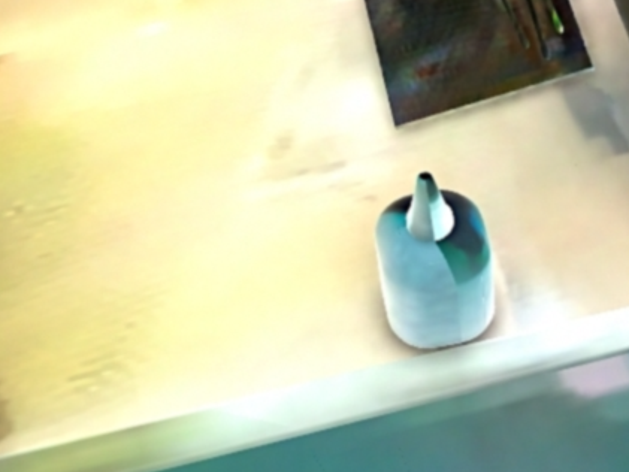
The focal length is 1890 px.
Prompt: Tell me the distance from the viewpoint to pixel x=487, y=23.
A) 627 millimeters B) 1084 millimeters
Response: B

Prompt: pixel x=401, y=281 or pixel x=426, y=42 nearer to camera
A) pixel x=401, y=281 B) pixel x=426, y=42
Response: A

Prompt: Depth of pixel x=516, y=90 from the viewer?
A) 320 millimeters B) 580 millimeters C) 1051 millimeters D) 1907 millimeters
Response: C

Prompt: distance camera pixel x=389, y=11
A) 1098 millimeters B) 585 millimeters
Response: A

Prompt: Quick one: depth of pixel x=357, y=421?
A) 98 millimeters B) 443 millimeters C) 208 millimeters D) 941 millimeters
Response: D

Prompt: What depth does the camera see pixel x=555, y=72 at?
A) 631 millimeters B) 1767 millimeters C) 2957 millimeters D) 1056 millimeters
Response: D

